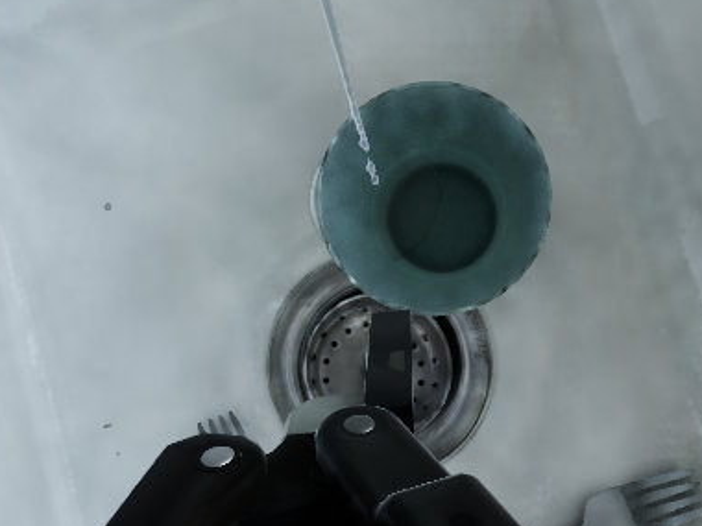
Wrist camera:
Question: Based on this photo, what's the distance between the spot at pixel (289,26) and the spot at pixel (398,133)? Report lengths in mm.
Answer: About 121 mm

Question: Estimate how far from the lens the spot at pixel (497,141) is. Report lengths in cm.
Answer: About 36.8 cm

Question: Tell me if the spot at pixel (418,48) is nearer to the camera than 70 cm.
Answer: Yes

